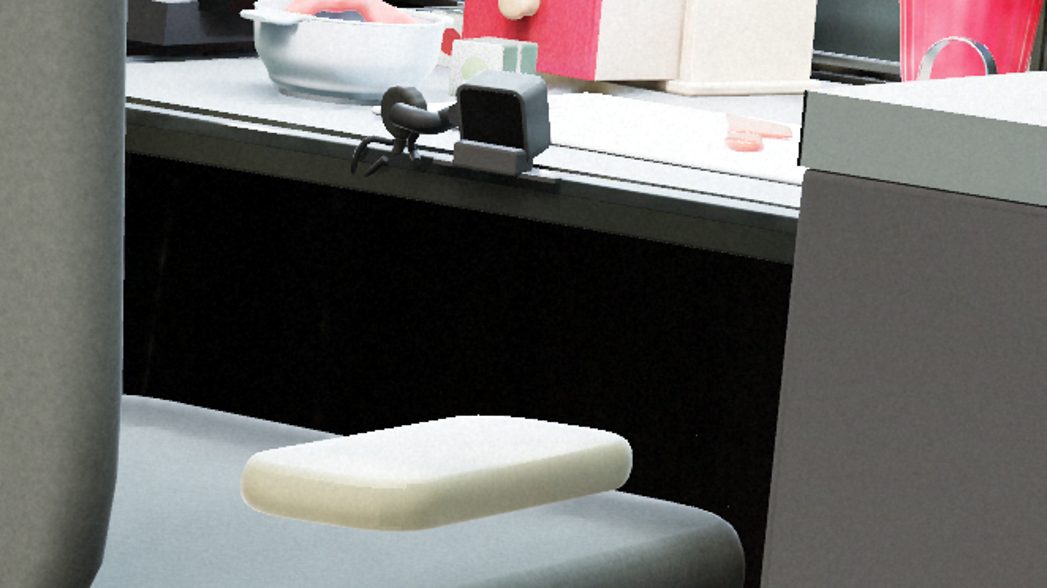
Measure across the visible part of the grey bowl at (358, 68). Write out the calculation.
Real span ~ 11.2 cm
Edges: (254, 46), (436, 62)
Apparent span = sqrt((436 - 254)**2 + (62 - 46)**2) = 183 px
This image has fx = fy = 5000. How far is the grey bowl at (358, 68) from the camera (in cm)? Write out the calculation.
Depth = focal length * real span / apparent span = 5000 * 11.2 / 183 = 306.0 cm
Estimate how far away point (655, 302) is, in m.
3.655
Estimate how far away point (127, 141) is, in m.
2.954
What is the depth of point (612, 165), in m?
2.874
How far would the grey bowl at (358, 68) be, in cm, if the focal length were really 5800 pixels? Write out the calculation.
Depth = focal length * real span / apparent span = 5800 * 11.2 / 183 = 355.0 cm
